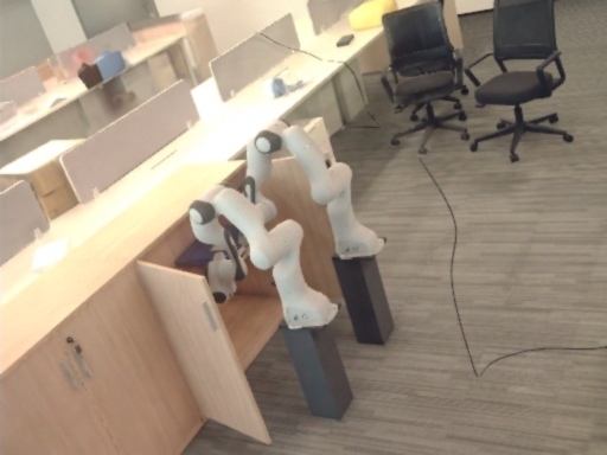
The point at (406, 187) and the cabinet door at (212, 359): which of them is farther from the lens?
the point at (406, 187)
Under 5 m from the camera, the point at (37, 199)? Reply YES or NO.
YES
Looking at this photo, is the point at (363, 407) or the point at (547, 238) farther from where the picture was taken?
the point at (547, 238)
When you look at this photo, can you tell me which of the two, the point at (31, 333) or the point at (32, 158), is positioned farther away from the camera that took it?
the point at (32, 158)
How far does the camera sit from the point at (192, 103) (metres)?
around 4.85 m
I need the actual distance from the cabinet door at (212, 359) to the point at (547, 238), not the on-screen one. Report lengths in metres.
around 1.95 m
